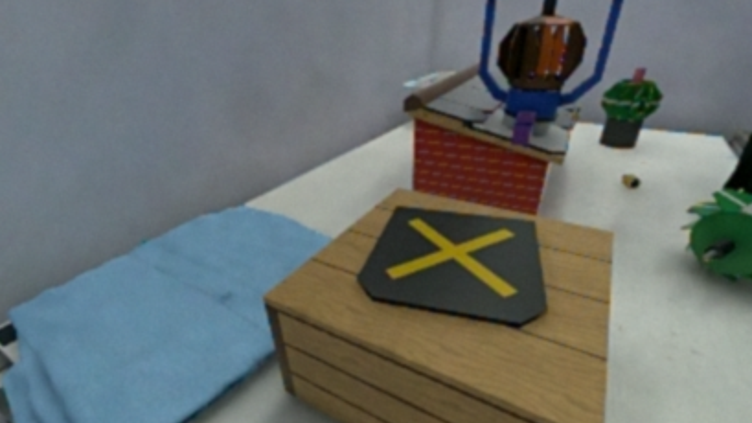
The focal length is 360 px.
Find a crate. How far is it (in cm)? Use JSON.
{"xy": [390, 383], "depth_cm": 21.5}
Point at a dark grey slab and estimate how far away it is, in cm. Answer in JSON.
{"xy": [434, 258], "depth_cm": 26.8}
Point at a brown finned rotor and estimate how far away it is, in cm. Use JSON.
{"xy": [513, 63], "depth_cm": 44.4}
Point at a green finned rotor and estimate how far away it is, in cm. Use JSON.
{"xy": [723, 230], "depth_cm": 36.9}
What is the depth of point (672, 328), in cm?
34.3
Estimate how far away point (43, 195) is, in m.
0.400
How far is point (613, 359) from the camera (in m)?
0.314
